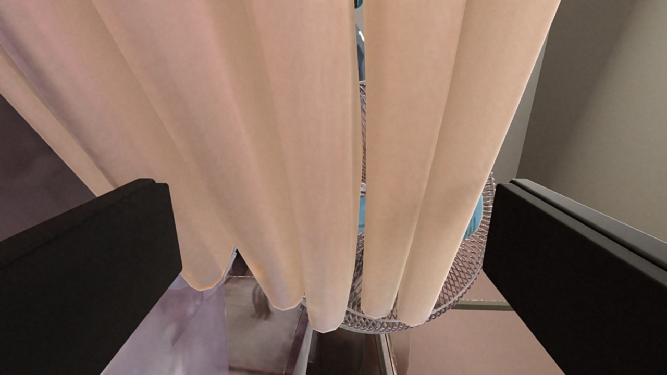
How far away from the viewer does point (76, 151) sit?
102 millimetres

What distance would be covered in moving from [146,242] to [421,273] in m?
0.093

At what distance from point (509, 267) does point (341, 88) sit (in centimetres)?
5.0

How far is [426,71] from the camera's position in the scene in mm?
59

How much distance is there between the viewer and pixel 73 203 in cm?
13.3

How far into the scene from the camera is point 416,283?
4.98 inches

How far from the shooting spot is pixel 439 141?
2.97 inches

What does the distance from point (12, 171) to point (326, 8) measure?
12.3cm

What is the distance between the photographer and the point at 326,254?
10.2 centimetres

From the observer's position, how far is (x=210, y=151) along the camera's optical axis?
0.250ft

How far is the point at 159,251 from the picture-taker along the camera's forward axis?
6.6cm

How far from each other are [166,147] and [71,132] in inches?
0.93

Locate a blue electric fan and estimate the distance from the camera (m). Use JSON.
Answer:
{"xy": [472, 226], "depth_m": 0.380}

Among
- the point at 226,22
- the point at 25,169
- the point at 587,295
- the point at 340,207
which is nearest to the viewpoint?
the point at 587,295

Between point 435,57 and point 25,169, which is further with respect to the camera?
point 25,169

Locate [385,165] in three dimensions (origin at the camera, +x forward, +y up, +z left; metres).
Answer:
(0.079, 0.006, -0.013)

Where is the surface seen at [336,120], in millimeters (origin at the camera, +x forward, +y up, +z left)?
(69, 15, -1)

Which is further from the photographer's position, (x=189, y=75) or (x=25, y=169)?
(x=25, y=169)
